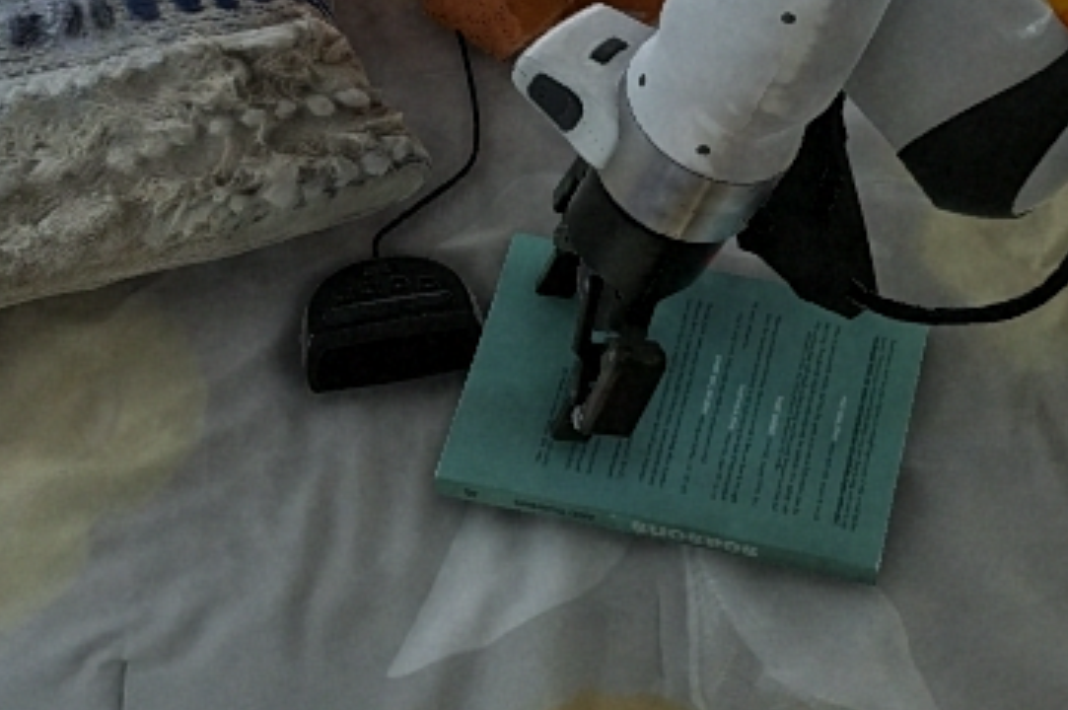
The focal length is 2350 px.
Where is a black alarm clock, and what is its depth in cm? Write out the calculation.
Position in the image: (394, 300)
Edge pixels: (302, 334), (478, 304)
Span in pixels = √((478 − 302)² + (334 − 304)²) = 179 px
Physical span ≈ 9.6 cm
Distance = focal length × physical span ÷ span in pixels = 2350 × 9.6 ÷ 179 = 126.0 cm
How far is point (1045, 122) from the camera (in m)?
1.038
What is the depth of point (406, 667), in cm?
119.6
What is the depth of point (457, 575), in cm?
122.3
